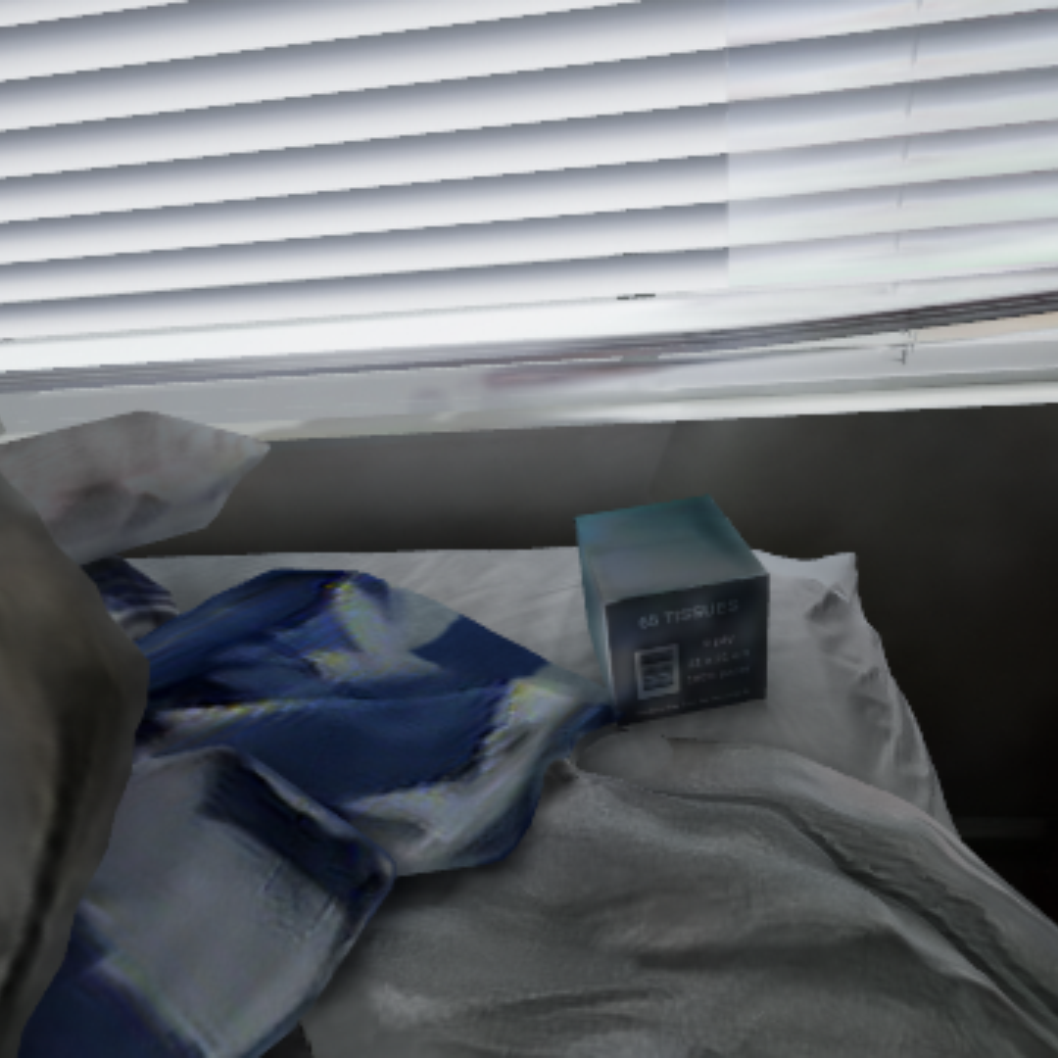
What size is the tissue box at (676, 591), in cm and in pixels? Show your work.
Actual size: about 16.1 cm
Endpoints: (662, 502), (696, 710)
Apparent size = sqrt((696 - 662)^2 + (710 - 502)^2) = 211 px
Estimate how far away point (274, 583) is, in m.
0.574
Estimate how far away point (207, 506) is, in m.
0.626
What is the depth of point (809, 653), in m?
0.584
